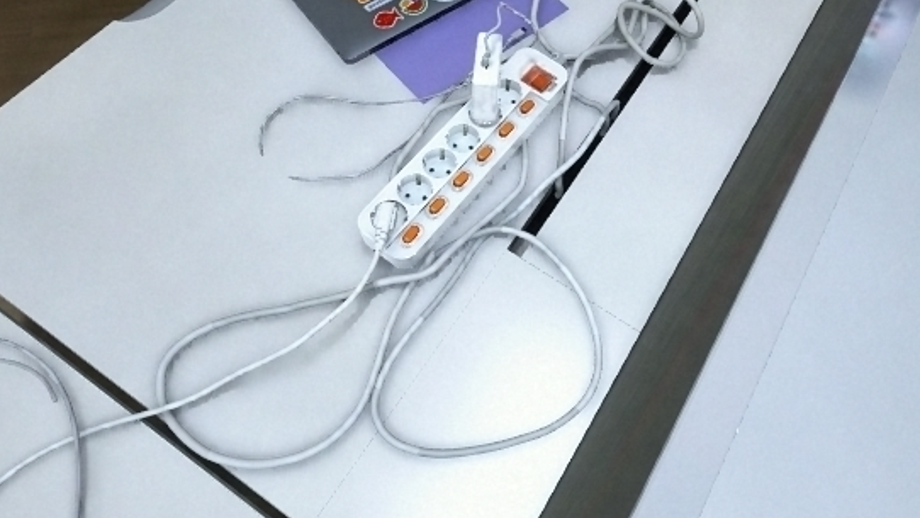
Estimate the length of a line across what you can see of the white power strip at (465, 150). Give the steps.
Real span ≈ 7.9 cm
Endpoints: (443, 129), (493, 176)
Apparent span = √((493 - 443)² + (176 - 129)²) = 69 px
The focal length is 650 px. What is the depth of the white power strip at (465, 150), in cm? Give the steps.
Distance = focal length × real span / apparent span = 650 × 7.9 / 69 = 74.4 cm
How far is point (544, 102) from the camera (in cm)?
77.7
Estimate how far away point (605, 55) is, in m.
0.875
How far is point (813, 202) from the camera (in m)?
0.326
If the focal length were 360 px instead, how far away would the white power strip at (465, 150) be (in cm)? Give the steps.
Distance = focal length × real span / apparent span = 360 × 7.9 / 69 = 41.2 cm
